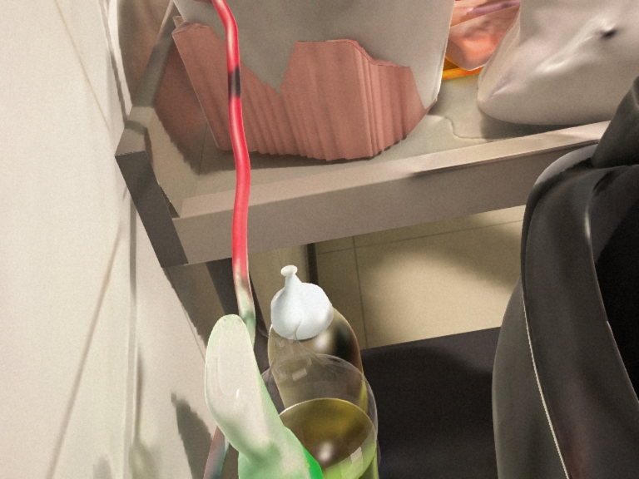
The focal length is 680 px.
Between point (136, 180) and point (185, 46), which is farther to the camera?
point (185, 46)

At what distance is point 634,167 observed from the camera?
0.46 meters

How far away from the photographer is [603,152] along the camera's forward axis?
46.6cm

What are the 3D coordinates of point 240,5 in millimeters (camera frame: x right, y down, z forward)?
(-61, -180, 522)

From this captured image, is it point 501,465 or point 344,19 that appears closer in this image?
point 501,465

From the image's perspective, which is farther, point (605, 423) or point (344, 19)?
point (344, 19)

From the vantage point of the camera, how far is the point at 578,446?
1.004 ft

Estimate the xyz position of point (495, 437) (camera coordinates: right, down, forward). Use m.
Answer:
(0.110, 0.123, 0.424)

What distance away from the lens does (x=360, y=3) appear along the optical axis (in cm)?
51.2

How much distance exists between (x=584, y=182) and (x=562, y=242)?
0.235ft

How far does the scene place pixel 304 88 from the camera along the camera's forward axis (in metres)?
0.56

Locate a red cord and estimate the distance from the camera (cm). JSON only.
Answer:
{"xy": [235, 96], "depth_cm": 43.2}

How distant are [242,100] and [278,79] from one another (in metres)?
0.05

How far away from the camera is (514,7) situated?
706mm

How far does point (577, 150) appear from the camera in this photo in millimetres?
498

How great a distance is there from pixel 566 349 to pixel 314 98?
1.018ft

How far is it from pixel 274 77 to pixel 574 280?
1.008ft

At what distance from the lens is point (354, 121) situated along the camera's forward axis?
1.897 ft
